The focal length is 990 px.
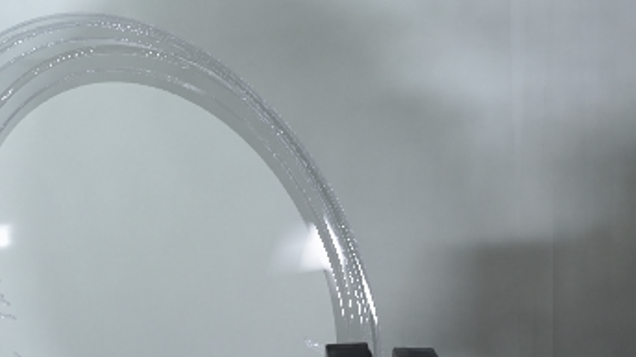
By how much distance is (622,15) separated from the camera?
0.17 metres

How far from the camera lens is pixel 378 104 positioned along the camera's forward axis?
193mm

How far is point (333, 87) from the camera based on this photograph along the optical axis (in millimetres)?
197

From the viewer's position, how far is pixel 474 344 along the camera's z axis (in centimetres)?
19.3

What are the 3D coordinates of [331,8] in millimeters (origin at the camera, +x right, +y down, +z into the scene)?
(3, -33, 194)

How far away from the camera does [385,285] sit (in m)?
0.20

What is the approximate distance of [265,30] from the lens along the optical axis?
0.663 ft

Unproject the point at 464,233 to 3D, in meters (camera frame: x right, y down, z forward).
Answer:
(0.027, 0.010, 0.190)

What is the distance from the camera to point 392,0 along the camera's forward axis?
7.40 inches

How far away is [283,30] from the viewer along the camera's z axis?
200mm

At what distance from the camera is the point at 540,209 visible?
18.2cm
